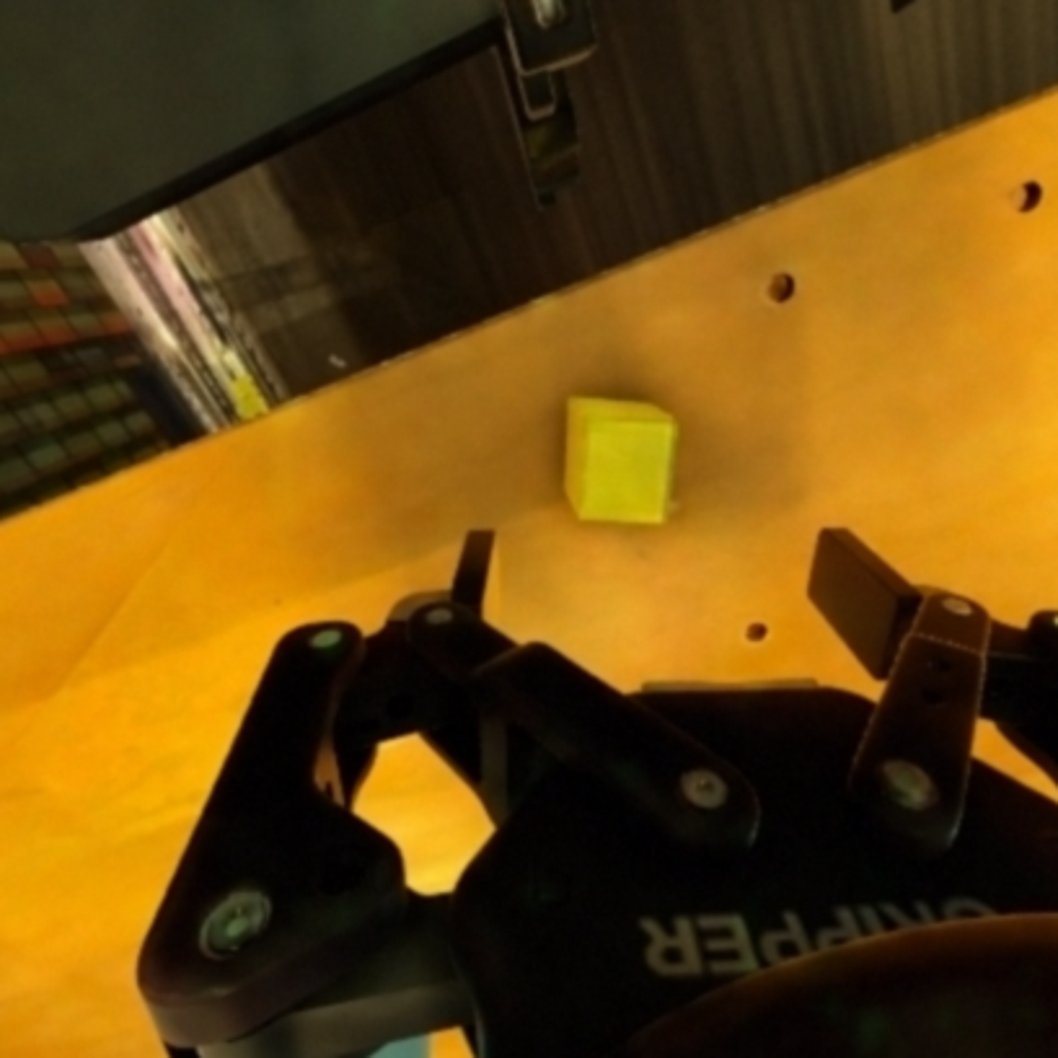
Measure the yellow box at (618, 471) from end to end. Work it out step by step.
True span ≈ 3.9 cm
Edges: (616, 519), (623, 401)
Span in the image = √((623 − 616)² + (519 − 401)²) = 118 px
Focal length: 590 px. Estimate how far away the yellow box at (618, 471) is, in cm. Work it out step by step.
Depth = focal length × true span / span in the image = 590 × 3.9 / 118 = 19.5 cm
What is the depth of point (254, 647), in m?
0.232
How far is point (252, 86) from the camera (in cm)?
16.2
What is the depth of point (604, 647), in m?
0.243
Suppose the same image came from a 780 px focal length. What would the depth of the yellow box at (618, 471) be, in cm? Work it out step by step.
Depth = focal length × true span / span in the image = 780 × 3.9 / 118 = 25.8 cm
